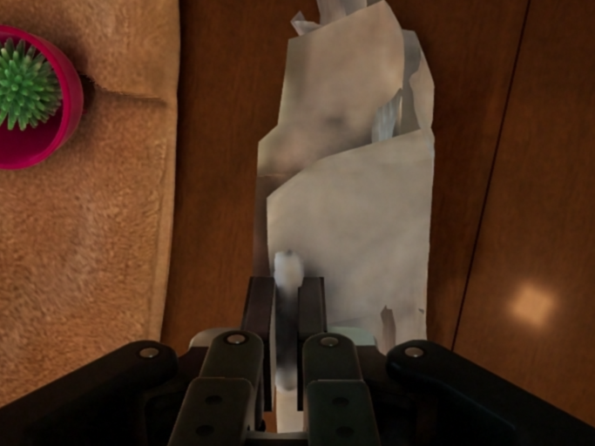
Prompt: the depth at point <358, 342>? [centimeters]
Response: It's roughly 16.7 centimeters from the lens.

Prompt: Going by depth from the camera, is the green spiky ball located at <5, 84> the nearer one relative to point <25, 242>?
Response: yes

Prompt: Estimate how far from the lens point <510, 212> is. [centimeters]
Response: Maybe 30.8 centimeters.

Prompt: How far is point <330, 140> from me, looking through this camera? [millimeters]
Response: Approximately 206 millimeters.

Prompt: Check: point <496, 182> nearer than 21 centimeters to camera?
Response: no

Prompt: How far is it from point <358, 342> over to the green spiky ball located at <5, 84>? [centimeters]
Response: Roughly 19.8 centimeters in a straight line.

